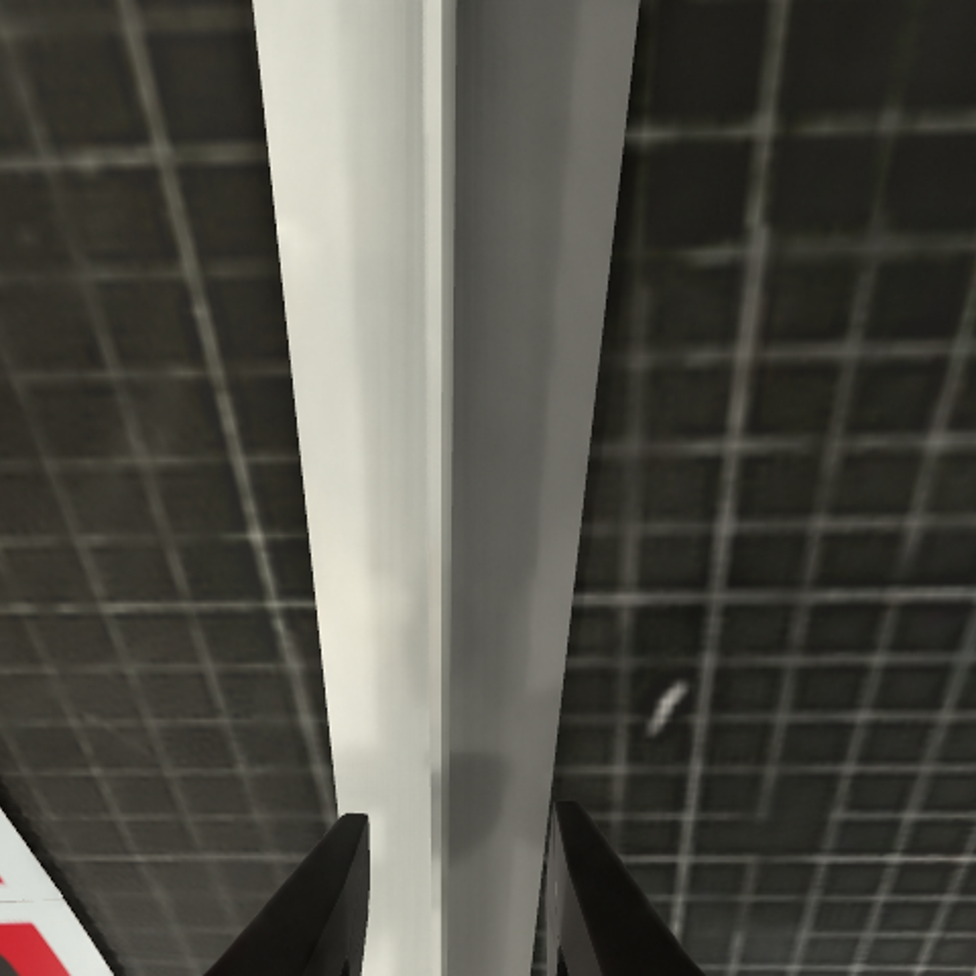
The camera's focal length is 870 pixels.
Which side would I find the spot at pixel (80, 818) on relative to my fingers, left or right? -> left
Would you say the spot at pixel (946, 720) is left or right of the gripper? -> right
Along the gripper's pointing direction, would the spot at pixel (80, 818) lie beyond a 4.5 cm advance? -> no
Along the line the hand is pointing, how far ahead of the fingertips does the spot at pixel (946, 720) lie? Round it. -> 1 cm
